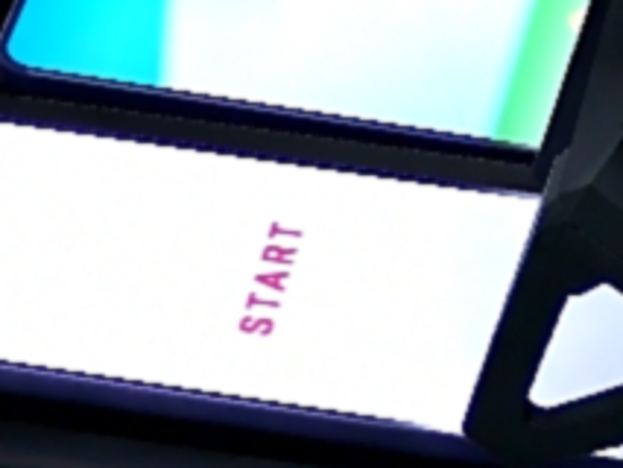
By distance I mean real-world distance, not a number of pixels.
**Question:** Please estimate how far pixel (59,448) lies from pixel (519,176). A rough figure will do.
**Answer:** The segment joining pixel (59,448) and pixel (519,176) has a length of 12 cm.

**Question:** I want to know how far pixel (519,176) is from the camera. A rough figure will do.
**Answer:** Pixel (519,176) is at a depth of 109 cm.

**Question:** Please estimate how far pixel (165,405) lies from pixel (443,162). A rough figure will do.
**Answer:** The segment joining pixel (165,405) and pixel (443,162) has a length of 10 cm.

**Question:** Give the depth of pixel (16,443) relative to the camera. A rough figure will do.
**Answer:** Seen from the camera, pixel (16,443) lies at a depth of 103 cm.

